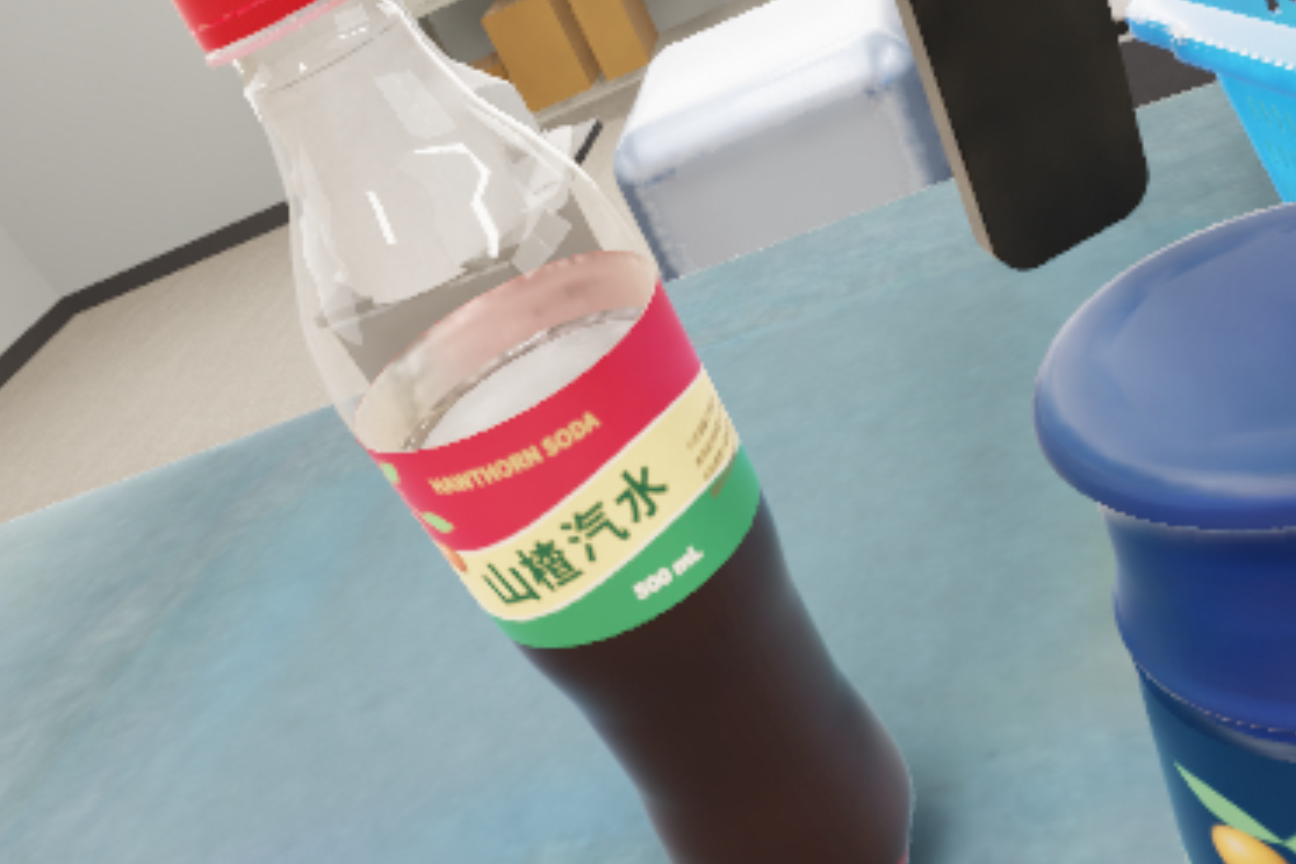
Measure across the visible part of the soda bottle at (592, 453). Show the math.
Physical size ≈ 5.9 cm
Endpoints: (435, 542), (713, 386)
Size in the image = sqrt((713 - 435)^2 + (542 - 386)^2) = 319 px
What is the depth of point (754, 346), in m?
0.56
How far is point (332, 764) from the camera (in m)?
0.44
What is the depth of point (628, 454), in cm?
21.7
